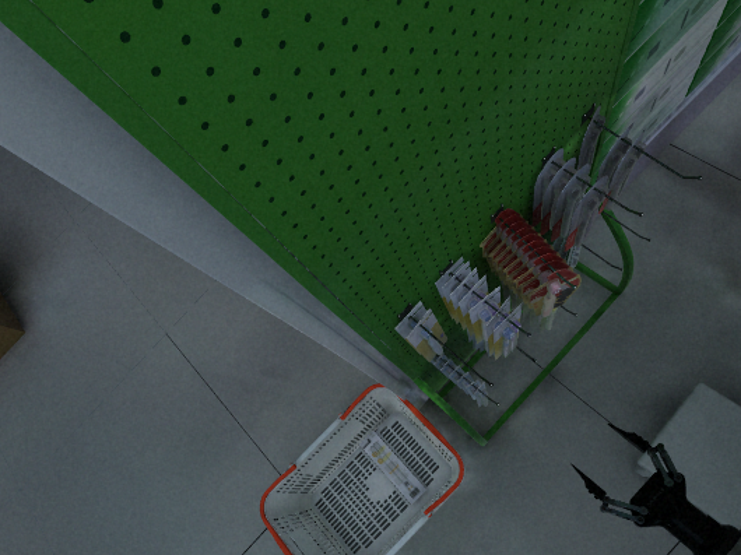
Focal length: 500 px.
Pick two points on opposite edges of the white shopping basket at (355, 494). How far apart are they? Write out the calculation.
Actual size ≈ 34.9 cm
Opposite edges: (310, 445), (406, 542)
Apparent size = √((406 − 310)² + (542 − 445)²) = 136 px
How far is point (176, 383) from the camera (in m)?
1.834
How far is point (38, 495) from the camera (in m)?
1.865
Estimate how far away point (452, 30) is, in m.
0.450
